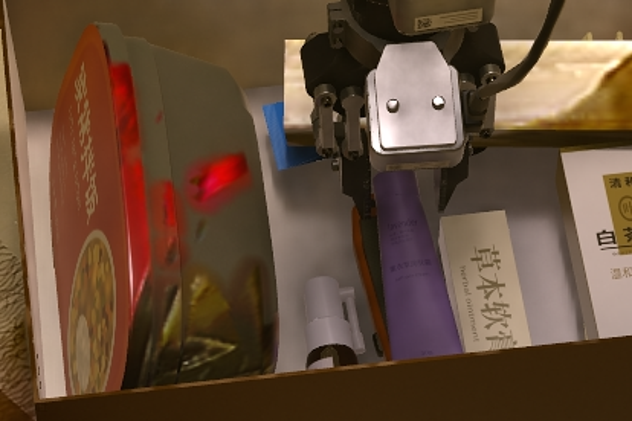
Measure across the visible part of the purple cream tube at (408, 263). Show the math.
True span ≈ 2.9 cm
Endpoints: (381, 267), (439, 260)
Span in the image = sqrt((439 - 381)^2 + (267 - 260)^2) = 58 px
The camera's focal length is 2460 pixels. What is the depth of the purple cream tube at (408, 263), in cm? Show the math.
Distance = focal length * true span / span in the image = 2460 * 2.9 / 58 = 123.0 cm
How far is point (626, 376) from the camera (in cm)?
113.1
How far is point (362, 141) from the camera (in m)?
1.183
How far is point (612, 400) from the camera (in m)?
1.149
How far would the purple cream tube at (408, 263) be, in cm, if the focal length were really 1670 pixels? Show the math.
Distance = focal length * true span / span in the image = 1670 * 2.9 / 58 = 83.5 cm
